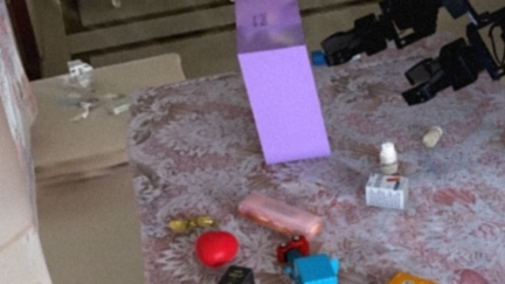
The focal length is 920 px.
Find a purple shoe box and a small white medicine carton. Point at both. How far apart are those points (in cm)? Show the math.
Purple shoe box: at (296, 127), depth: about 172.2 cm
Small white medicine carton: at (393, 187), depth: about 158.1 cm
Gap across the image: about 20.4 cm
Depth gap = 172.2 - 158.1 = 14.1 cm
Distance = sqrt(gap across the image^2 + depth gap^2) = sqrt(20.4^2 + 14.1^2) = 24.8 cm
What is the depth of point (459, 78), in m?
1.538
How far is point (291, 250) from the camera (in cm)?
148.0
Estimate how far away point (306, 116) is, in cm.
171.1
